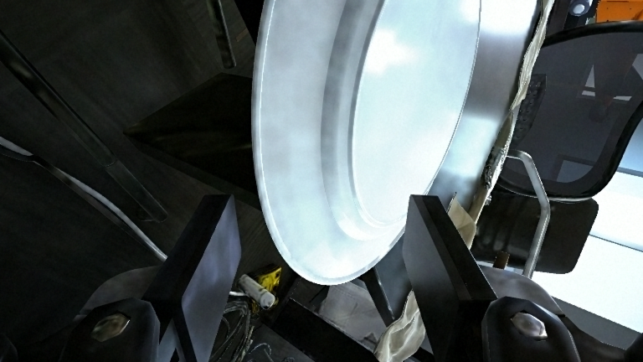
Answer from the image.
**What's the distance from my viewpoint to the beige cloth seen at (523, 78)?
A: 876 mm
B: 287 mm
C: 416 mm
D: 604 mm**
C

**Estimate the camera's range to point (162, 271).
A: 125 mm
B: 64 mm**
B

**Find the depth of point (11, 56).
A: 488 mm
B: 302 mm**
A

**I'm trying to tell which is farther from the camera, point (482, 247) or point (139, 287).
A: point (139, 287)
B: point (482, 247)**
B

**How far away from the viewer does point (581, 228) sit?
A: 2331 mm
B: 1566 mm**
B

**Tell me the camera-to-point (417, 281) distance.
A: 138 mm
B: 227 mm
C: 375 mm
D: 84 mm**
D

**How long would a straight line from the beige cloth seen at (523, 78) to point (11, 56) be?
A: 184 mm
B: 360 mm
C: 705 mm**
C

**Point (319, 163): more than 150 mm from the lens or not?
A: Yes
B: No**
B

